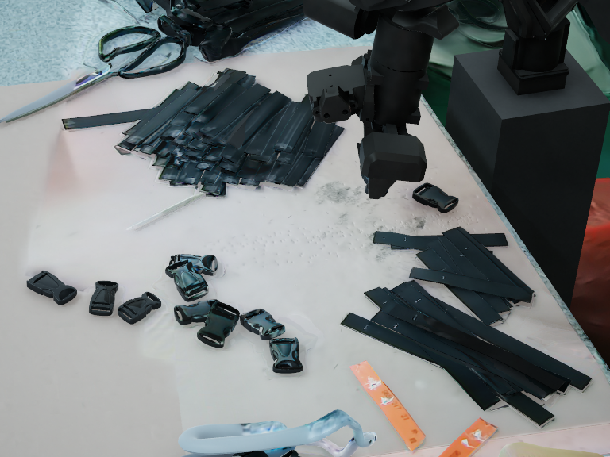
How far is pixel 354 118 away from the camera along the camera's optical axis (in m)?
1.967

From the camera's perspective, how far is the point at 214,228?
5.891 feet

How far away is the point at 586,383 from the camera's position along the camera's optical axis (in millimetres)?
1637

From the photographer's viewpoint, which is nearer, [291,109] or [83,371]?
[83,371]

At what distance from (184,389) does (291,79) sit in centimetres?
53.8

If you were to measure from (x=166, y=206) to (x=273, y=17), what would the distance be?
0.388m

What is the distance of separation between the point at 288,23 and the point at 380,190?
0.419 m

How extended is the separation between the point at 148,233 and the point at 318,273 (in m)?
0.182

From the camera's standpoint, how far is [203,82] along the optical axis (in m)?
2.006

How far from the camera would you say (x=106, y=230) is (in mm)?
1783

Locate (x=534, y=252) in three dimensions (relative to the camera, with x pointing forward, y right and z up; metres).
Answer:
(2.140, 0.282, -0.030)

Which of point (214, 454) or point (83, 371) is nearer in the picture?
point (214, 454)

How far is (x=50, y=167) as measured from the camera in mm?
1861

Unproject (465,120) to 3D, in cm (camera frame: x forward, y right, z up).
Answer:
(208.8, 19.3, 13.0)

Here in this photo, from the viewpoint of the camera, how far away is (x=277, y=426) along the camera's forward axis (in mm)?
1528

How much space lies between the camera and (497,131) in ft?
6.577

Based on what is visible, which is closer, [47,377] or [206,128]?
[47,377]
